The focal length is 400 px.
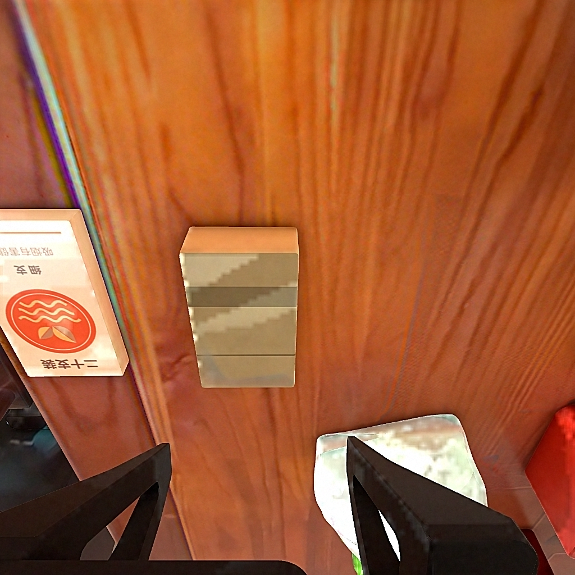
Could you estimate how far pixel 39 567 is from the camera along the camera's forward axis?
0.227 ft

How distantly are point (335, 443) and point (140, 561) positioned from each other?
0.746 ft

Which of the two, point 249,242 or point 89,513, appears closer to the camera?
point 89,513

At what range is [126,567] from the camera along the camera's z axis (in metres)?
0.069

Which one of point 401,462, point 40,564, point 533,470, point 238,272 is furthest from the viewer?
point 533,470

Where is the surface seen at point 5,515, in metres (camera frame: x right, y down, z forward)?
(-0.060, 0.049, 0.085)

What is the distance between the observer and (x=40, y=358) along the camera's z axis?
222mm

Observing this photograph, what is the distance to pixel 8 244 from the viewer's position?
17.9 cm

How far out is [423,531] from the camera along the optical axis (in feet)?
0.244

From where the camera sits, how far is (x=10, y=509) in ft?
0.287

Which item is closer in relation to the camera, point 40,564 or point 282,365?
point 40,564

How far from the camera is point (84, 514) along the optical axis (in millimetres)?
91

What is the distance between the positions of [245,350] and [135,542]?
3.79 inches

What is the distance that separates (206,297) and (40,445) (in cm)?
137.9

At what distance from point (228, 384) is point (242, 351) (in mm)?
27

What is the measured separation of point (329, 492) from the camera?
255mm

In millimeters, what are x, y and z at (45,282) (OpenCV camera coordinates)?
(-117, -3, 191)
